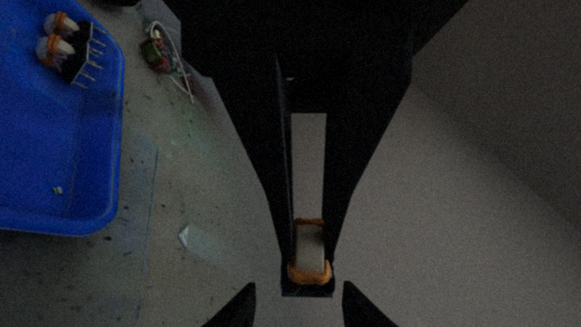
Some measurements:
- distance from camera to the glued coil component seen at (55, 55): 21.4 cm.
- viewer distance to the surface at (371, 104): 6.8 cm.
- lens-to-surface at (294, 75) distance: 8.5 cm.
